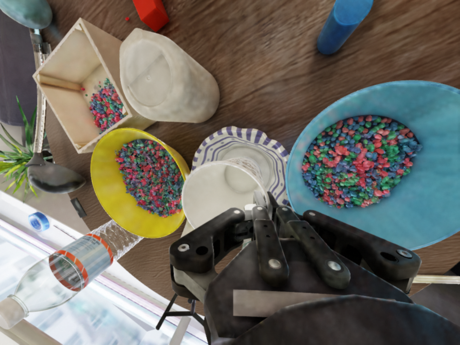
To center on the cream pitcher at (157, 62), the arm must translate left.
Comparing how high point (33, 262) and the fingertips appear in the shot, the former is lower.
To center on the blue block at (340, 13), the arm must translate right.
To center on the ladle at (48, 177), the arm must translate left.
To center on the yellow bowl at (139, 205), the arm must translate left.
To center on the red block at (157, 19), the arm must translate left.
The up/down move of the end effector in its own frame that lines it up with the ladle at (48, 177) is 1.5 cm down.
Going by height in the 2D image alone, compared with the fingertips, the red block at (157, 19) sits higher.
